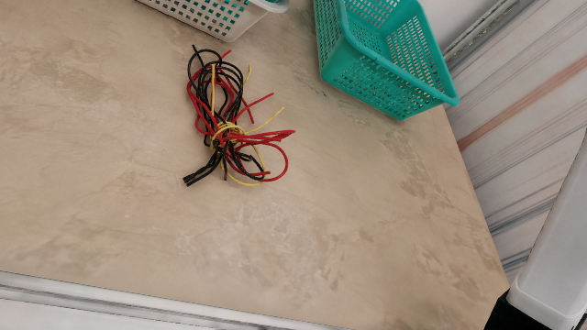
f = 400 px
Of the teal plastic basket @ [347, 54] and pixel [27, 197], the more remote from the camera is the teal plastic basket @ [347, 54].
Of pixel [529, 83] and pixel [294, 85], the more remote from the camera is pixel [529, 83].
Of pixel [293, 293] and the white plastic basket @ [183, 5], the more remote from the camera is the white plastic basket @ [183, 5].
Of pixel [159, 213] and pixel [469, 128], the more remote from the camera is pixel [469, 128].
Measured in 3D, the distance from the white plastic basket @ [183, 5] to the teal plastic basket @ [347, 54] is 24.9 centimetres.
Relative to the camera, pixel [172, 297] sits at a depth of 35.0 centimetres.
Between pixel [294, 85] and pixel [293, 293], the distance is 33.5 centimetres.
